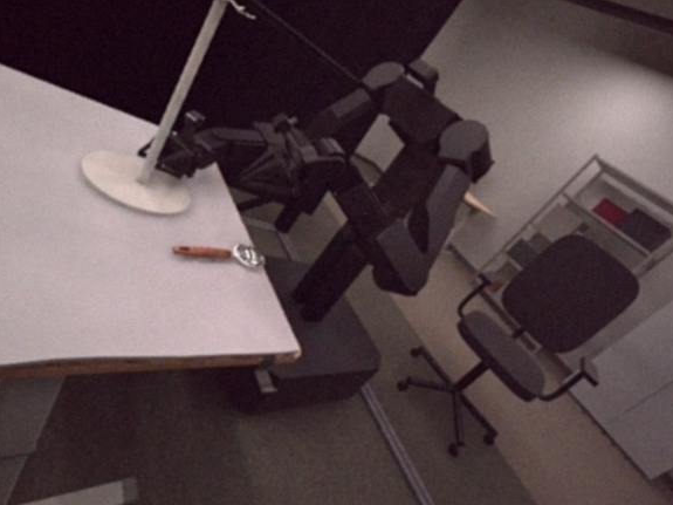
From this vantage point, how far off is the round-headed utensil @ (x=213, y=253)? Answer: about 74.5 cm
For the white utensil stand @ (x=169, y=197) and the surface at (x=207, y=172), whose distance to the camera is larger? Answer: the surface at (x=207, y=172)
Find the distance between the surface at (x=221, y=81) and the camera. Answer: about 194.9 cm
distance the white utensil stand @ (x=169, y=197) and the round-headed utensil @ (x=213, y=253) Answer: about 18.8 cm
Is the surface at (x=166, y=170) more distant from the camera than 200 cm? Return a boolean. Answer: false
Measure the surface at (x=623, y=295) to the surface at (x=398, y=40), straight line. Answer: about 167.9 cm
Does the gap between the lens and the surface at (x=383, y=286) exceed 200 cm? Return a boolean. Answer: false
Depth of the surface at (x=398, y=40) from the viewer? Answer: about 183.5 cm
